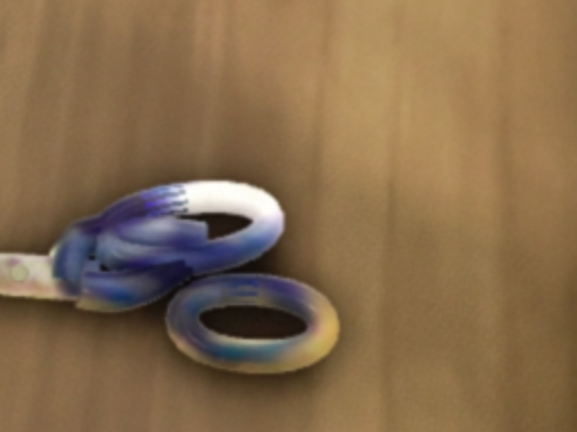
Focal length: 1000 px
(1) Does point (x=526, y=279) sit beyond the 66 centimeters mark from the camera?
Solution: no
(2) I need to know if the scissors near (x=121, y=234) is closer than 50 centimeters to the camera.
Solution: yes
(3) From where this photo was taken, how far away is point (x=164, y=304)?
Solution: about 25.8 centimeters
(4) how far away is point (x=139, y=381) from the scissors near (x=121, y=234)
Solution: about 3.7 centimeters
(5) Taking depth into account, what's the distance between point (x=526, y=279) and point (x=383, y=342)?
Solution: about 4.9 centimeters
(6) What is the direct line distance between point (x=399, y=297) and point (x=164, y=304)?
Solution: about 6.6 centimeters
